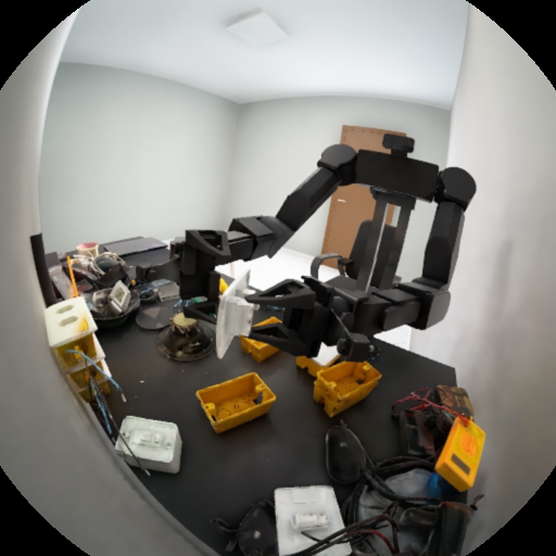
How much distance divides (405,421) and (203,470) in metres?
0.338

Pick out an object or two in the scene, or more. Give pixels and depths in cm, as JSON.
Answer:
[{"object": "socket box", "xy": [60, 325], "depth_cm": 22.2}, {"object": "white electrical box", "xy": [153, 443], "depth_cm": 21.2}, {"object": "yellow box", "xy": [230, 397], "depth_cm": 35.9}, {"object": "long black rod", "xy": [50, 298], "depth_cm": 29.7}, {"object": "white switch plate", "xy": [239, 320], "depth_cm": 25.9}]

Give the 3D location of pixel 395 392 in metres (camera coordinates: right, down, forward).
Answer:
(0.252, 0.245, 0.408)

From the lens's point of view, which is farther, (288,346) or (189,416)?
(189,416)

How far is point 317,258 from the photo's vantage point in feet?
5.157

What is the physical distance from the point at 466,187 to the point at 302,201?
1.674ft

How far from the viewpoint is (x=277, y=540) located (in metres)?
0.139

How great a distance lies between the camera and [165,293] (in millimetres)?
640

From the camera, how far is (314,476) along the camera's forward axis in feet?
0.797

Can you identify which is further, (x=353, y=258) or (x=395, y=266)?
(x=353, y=258)

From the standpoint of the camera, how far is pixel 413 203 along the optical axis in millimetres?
688

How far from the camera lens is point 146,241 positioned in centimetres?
107.9

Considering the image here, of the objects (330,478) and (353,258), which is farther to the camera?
(353,258)

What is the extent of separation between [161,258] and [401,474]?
1.063 meters

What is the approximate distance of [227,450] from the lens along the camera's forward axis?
270mm

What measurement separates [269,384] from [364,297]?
24.3 cm

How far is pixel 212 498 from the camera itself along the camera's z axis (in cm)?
19.2

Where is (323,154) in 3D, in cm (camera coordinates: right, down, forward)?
(15.2, -41.5, 69.4)
